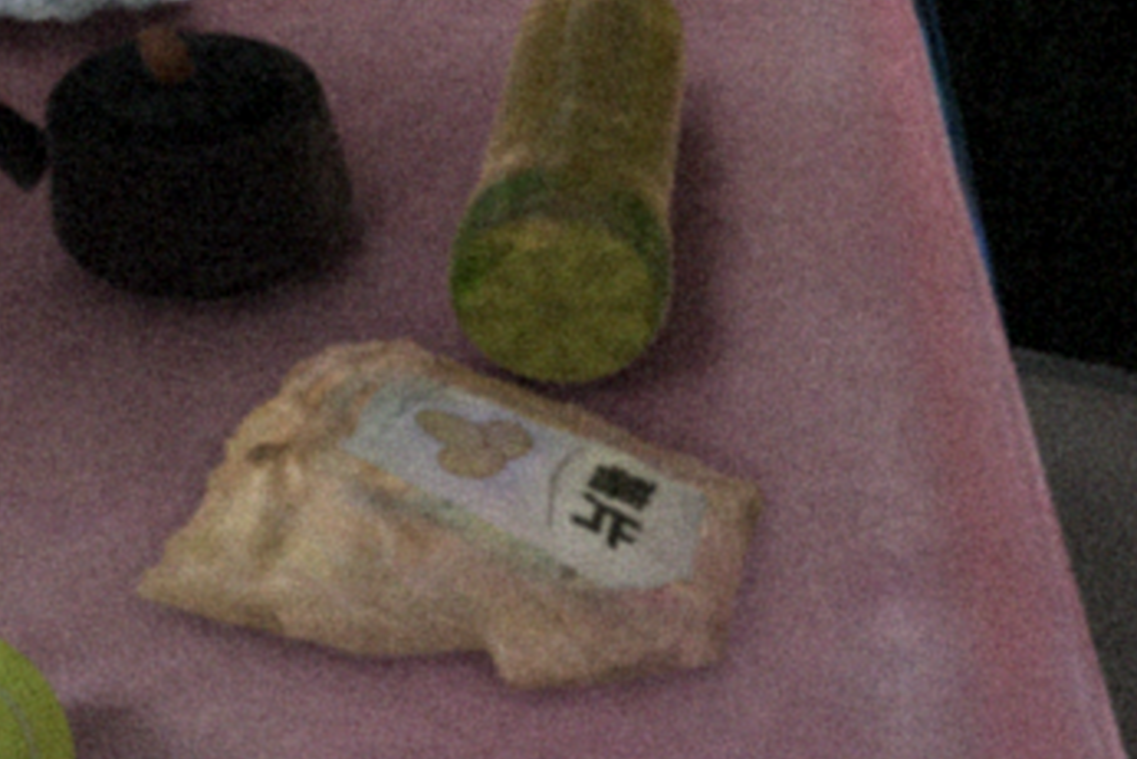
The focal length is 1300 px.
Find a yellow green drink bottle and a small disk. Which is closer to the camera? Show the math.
Yellow green drink bottle: pixel (573, 215), depth ≈ 35.8 cm
Small disk: pixel (146, 90), depth ≈ 39.6 cm
Compare the depths: 35.8 < 39.6
Closer: yellow green drink bottle
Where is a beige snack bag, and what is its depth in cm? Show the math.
Position in the image: (455, 471)
Opposite edges: (226, 457), (738, 591)
Apparent span = √((738 − 226)² + (591 − 457)²) = 529 px
Real span ≈ 14.2 cm
Distance = focal length × real span ÷ apparent span = 1300 × 14.2 ÷ 529 = 34.9 cm
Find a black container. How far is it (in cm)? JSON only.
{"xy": [277, 179], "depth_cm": 40.2}
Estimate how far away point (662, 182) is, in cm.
40.4
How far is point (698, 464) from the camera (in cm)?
37.0
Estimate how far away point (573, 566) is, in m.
0.328
